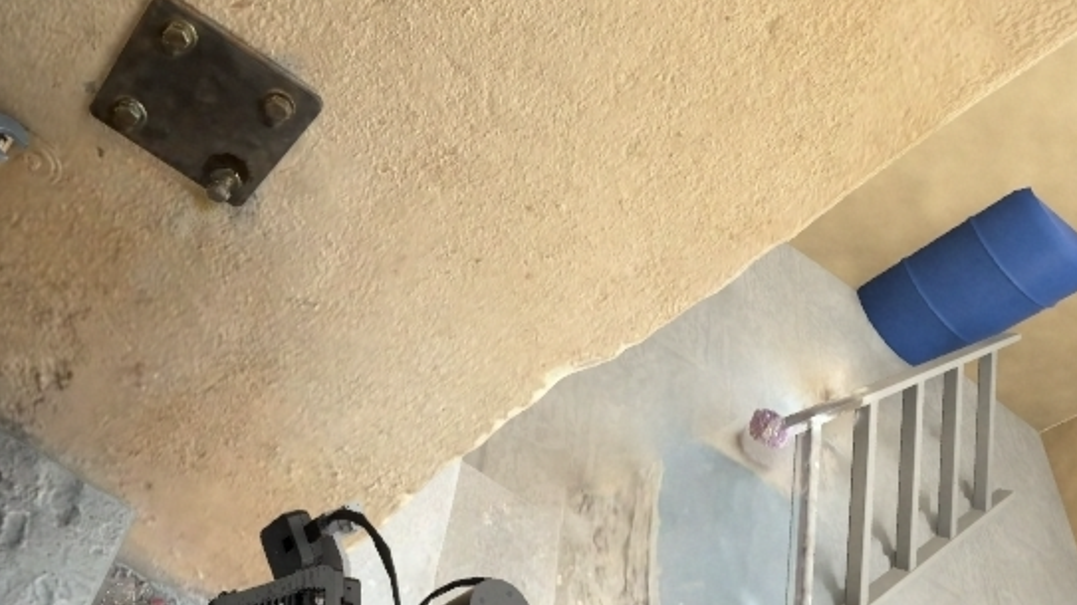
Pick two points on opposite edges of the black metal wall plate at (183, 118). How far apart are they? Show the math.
True size ~ 11.5 cm
Edge pixels: (123, 51), (283, 156)
Apparent size = sqrt((283 - 123)**2 + (156 - 51)**2) = 191 px
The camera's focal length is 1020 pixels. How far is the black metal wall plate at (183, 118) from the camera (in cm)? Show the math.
Distance from the camera = focal length * true size / apparent size = 1020 * 11.5 / 191 = 61.4 cm
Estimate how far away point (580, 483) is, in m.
2.135
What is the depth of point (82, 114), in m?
0.663
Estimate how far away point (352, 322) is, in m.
0.749
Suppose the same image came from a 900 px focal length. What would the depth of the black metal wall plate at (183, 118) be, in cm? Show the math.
Distance from the camera = focal length * true size / apparent size = 900 * 11.5 / 191 = 54.2 cm
